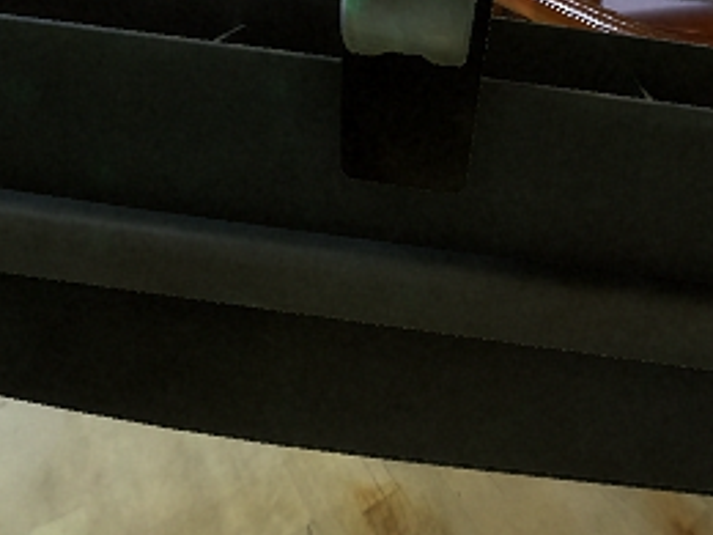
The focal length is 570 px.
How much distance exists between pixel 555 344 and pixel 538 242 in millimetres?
20

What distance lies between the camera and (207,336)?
136 millimetres

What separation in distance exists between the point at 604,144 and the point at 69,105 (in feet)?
0.29

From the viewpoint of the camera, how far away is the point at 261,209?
0.357ft

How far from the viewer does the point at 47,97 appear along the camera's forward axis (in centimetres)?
10.3

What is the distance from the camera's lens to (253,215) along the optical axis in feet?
0.36

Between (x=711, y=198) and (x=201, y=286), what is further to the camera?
(x=201, y=286)

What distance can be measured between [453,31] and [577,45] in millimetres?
74

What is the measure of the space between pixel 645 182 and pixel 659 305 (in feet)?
0.08

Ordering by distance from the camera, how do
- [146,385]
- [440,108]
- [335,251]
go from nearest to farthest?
[440,108]
[335,251]
[146,385]

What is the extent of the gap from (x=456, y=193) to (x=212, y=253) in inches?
1.80

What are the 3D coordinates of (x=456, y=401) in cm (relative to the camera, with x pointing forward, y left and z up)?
(13.5, -2.4, -3.0)

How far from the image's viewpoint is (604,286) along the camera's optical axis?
99mm

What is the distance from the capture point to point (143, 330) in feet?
0.46

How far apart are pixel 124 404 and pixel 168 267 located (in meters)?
0.06

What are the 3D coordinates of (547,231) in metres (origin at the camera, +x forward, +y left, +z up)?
(0.099, -0.035, 0.007)

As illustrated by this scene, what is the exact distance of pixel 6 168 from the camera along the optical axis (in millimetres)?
115

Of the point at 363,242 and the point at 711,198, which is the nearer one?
the point at 711,198

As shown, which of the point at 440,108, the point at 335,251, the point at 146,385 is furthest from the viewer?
the point at 146,385

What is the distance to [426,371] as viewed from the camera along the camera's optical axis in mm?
130

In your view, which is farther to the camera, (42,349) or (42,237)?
(42,349)

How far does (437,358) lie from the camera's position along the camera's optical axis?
0.13m

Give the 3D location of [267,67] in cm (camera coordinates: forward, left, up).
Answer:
(9.0, 1.3, 3.2)
